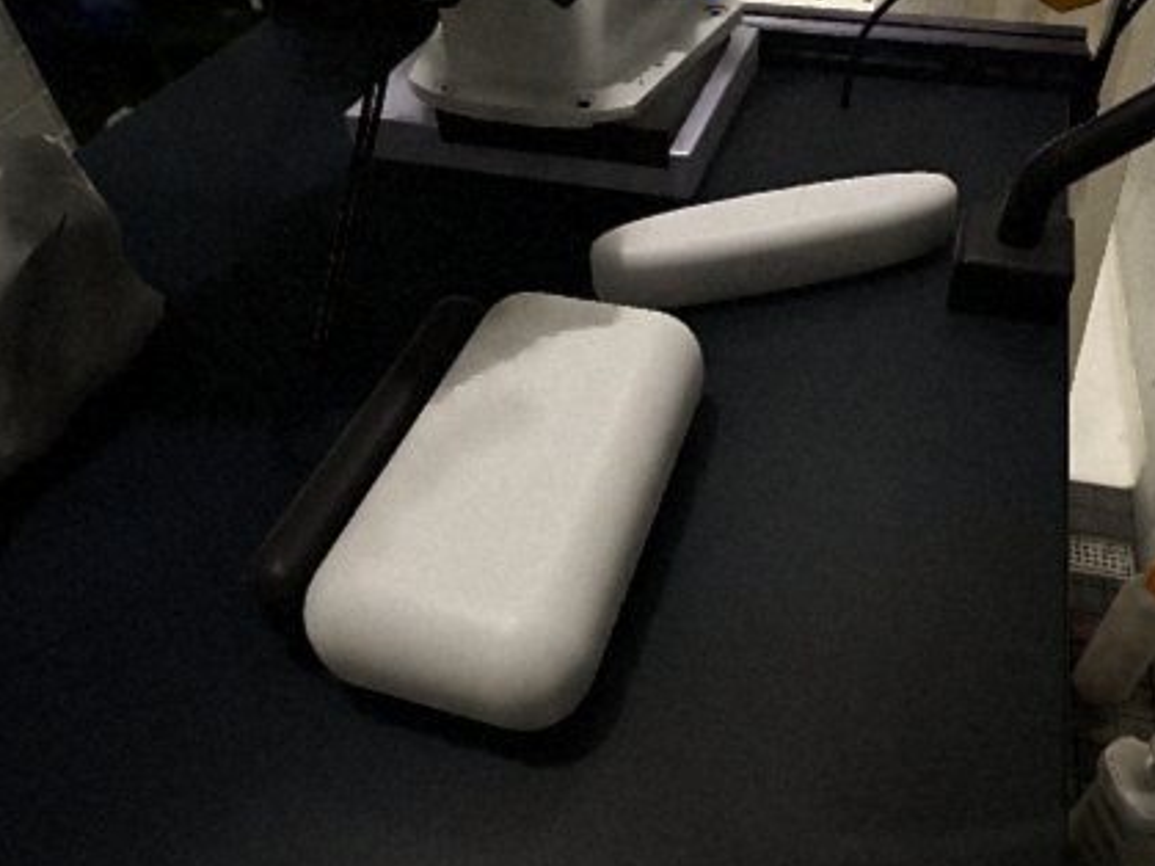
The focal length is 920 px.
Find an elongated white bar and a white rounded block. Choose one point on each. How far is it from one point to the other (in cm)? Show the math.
Elongated white bar: at (820, 235), depth ≈ 42.3 cm
White rounded block: at (536, 461), depth ≈ 30.7 cm
Gap in the image plane ≈ 15.2 cm
Depth gap = 42.3 - 30.7 = 11.6 cm
Straight-line distance = √(gap in the image plane² + depth gap²) = √(15.2² + 11.6²) = 19.1 cm
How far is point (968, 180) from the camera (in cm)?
50.6
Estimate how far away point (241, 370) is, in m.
0.424
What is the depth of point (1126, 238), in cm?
178.0
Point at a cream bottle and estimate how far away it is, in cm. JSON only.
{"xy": [1139, 826], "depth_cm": 90.0}
